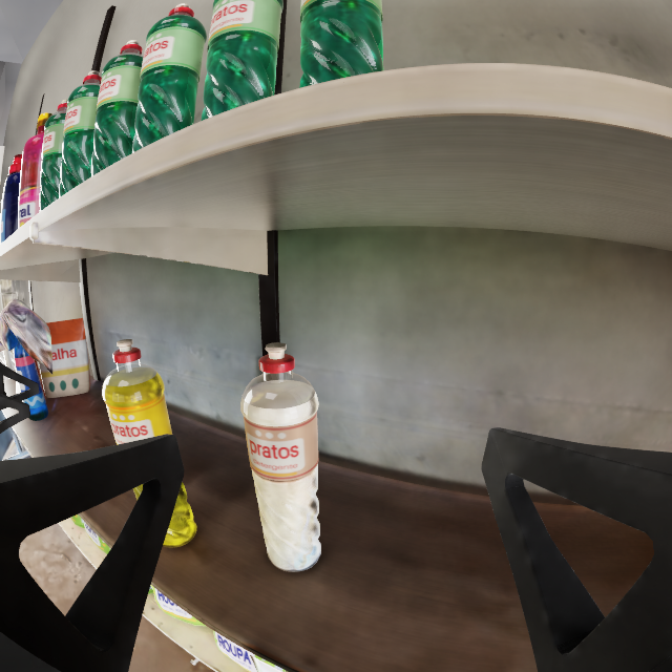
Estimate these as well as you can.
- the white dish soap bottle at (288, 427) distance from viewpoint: 24.5 centimetres.
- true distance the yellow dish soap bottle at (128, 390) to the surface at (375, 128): 28.1 centimetres.
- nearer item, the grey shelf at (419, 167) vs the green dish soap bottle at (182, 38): The grey shelf.
